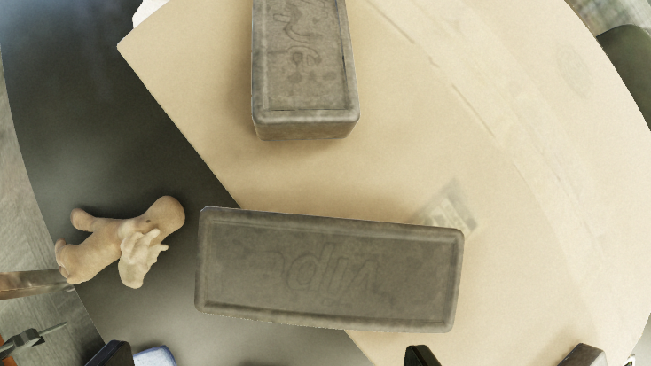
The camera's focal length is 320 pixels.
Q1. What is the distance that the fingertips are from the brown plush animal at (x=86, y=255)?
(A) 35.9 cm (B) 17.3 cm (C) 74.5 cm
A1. (A)

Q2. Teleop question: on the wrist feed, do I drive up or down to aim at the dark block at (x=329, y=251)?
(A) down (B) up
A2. (B)

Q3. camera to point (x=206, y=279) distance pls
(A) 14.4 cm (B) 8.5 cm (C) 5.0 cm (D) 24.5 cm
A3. (A)

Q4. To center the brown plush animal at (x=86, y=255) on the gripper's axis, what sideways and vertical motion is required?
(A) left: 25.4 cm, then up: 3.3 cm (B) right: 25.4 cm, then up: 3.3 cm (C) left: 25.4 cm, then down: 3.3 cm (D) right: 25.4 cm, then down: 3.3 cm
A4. (C)

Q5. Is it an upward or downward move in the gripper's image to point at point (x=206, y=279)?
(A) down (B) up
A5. (B)

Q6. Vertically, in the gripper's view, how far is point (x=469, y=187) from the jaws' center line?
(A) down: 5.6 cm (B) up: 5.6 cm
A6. (B)

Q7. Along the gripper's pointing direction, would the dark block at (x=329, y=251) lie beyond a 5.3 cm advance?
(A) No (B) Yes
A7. (A)

